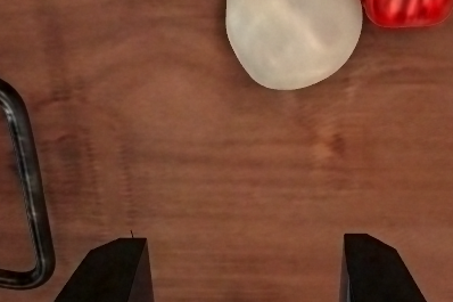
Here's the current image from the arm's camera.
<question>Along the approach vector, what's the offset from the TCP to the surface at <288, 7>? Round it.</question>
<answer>The surface at <288, 7> is 0.11 metres ahead.</answer>
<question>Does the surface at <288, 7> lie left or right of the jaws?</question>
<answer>Right, I think.</answer>
